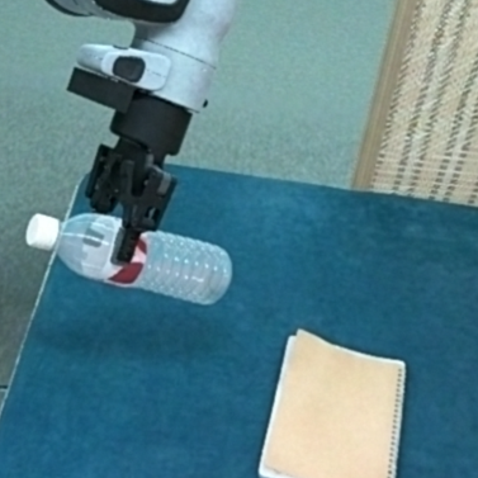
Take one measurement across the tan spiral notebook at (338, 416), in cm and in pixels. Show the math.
Real size ≈ 15.1 cm
Opposite edges: (273, 402), (400, 431)
Size in the image = sqrt((400 - 273)^2 + (431 - 402)^2) = 130 px
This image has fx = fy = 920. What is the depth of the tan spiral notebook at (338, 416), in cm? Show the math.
Distance from the camera = focal length * real size / size in the image = 920 * 15.1 / 130 = 106.9 cm
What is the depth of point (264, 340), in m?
1.165
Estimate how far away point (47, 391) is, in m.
1.083
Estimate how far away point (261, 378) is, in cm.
112.1
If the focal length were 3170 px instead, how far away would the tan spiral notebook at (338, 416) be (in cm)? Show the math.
Distance from the camera = focal length * real size / size in the image = 3170 * 15.1 / 130 = 368.2 cm
